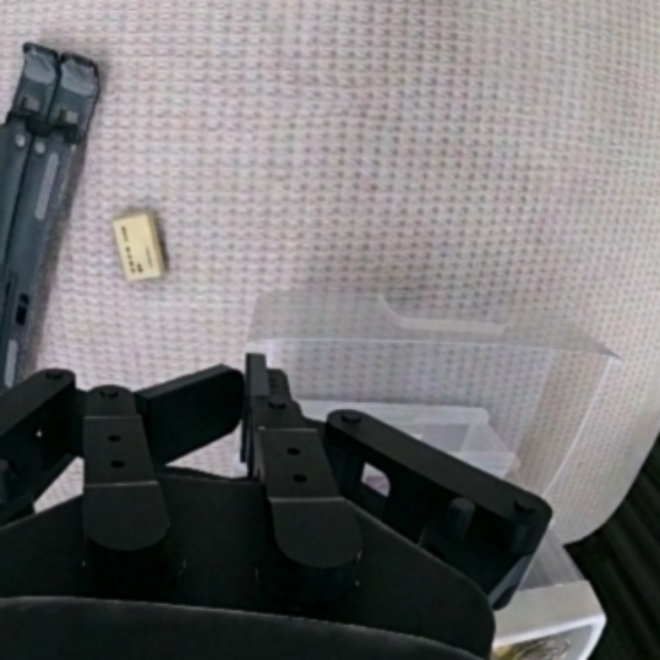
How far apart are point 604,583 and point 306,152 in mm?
769

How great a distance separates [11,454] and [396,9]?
30.5cm

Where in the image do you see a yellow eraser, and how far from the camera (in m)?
(140, 242), 0.270 m

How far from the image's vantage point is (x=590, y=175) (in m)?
0.31

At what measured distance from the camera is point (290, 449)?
87 mm

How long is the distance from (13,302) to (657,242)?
0.53 metres

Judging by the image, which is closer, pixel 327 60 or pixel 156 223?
pixel 327 60

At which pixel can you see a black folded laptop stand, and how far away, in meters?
(13, 225), 0.251 meters

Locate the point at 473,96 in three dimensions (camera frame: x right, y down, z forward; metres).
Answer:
(0.102, -0.152, 0.275)

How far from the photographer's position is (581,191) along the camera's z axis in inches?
12.45

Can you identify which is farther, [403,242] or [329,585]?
[403,242]

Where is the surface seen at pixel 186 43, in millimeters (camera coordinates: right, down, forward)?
(-84, -176, 235)

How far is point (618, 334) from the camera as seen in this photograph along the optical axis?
383mm

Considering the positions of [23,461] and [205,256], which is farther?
[205,256]

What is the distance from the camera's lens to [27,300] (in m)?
0.27

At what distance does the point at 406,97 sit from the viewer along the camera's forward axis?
27.0 cm

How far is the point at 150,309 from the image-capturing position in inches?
12.11

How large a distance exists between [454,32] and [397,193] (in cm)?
11.8

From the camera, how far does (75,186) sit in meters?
0.26
